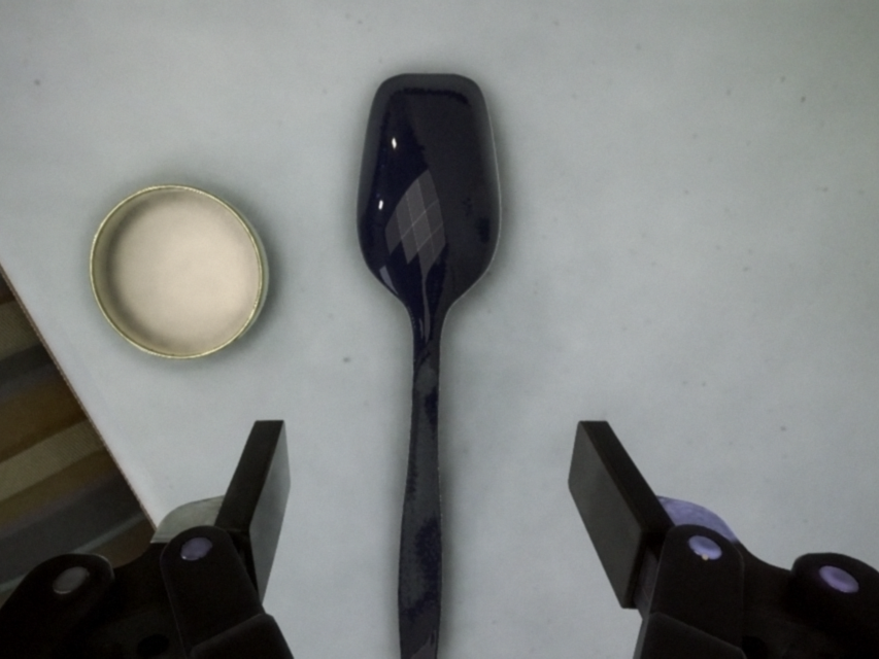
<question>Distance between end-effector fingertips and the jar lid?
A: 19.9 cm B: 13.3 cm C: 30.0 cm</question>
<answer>B</answer>
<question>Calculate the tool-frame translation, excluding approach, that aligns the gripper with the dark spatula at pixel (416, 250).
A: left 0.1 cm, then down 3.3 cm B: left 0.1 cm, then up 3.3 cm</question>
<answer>B</answer>
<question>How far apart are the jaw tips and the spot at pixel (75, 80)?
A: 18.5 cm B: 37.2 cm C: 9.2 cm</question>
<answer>A</answer>
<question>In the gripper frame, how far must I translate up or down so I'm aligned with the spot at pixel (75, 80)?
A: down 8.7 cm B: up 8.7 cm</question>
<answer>B</answer>
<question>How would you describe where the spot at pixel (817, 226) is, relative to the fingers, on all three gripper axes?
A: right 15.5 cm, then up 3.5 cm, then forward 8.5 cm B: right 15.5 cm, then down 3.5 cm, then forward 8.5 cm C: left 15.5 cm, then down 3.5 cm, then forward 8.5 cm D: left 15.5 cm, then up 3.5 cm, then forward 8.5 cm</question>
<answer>A</answer>
